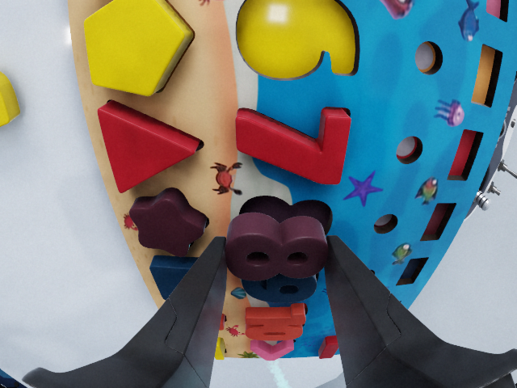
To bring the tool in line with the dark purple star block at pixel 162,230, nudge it left.
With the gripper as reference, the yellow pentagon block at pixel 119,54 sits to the left.
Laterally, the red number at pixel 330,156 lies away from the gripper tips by 2 cm right.
